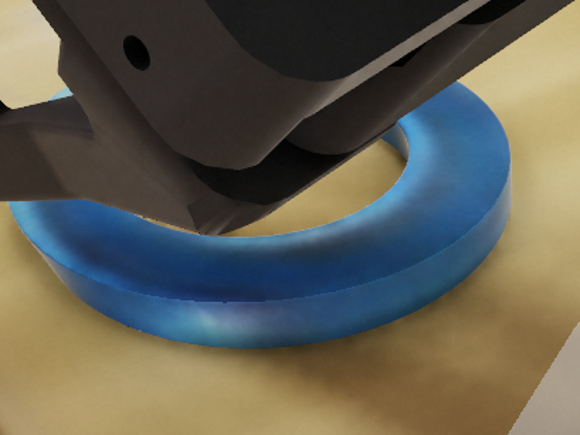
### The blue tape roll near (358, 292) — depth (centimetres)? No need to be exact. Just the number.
21

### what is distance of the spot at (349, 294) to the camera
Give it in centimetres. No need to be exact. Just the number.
21

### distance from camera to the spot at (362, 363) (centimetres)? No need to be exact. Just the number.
21

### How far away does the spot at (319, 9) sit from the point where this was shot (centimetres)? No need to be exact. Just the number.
10

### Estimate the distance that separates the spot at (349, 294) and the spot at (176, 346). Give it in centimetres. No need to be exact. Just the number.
2

